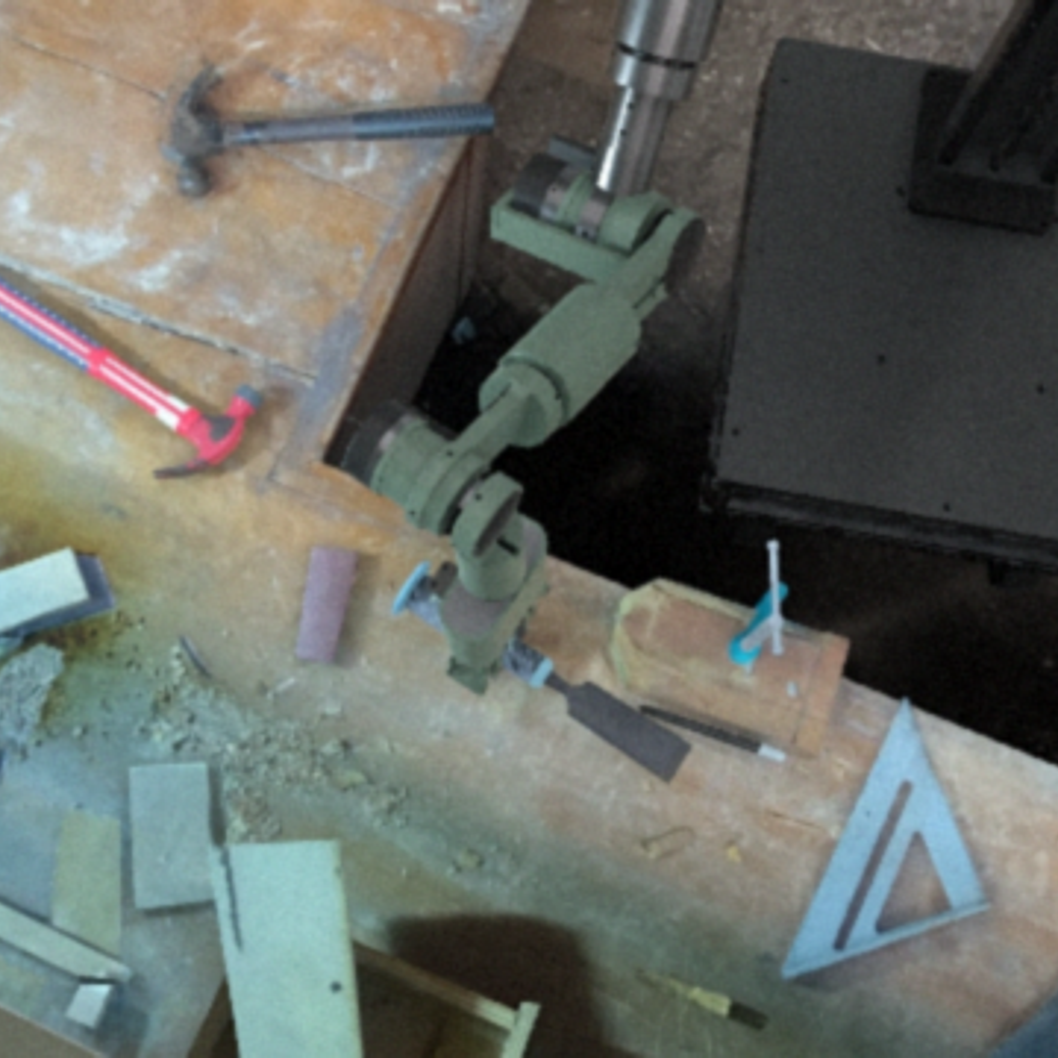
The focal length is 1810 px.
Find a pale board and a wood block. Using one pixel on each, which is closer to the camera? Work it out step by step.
Pale board: at (318, 1018), depth ≈ 134.7 cm
Wood block: at (762, 706), depth ≈ 150.4 cm
Depths: 134.7 < 150.4
Answer: pale board
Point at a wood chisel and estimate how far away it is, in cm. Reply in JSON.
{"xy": [609, 718], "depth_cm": 145.1}
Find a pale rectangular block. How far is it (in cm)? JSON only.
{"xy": [30, 586], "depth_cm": 152.2}
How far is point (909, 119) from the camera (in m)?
2.183
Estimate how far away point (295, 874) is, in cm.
138.9
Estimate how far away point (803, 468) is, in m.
2.055
